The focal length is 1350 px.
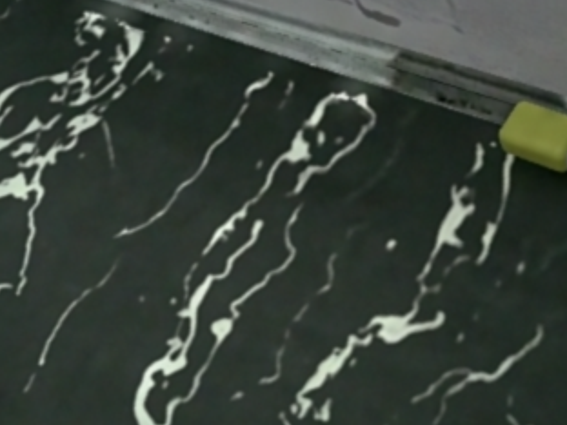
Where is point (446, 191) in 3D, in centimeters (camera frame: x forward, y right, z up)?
(42.6, 5.1, 0.7)

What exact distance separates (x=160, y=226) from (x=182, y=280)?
25 mm

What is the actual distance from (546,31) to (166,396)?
16.7 centimetres

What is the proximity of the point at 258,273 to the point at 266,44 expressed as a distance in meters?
0.132

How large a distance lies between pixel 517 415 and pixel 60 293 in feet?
0.532

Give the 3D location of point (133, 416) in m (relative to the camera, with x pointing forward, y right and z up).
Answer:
(0.419, -0.046, -0.063)

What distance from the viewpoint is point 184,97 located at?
48.5 cm

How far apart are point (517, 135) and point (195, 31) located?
0.468ft

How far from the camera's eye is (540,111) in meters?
0.416

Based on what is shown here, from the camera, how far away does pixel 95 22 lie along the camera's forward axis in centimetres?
52.2

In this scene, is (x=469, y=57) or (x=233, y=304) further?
(x=469, y=57)

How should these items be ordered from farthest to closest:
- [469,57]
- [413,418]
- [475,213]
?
[469,57], [475,213], [413,418]

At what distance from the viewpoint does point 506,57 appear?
1.513 feet

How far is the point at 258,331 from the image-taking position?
16.55 inches

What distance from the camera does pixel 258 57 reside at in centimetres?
48.4

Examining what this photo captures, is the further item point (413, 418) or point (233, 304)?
point (233, 304)

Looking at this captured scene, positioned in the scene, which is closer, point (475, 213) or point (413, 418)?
point (413, 418)

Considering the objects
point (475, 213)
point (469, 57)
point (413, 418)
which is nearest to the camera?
point (413, 418)

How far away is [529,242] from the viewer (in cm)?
40.6

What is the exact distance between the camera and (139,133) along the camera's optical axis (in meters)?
0.483

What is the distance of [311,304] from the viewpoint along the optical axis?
419 millimetres

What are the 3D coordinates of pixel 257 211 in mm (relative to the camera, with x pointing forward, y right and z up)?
(446, -9, 0)

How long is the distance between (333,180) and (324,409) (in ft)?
0.268
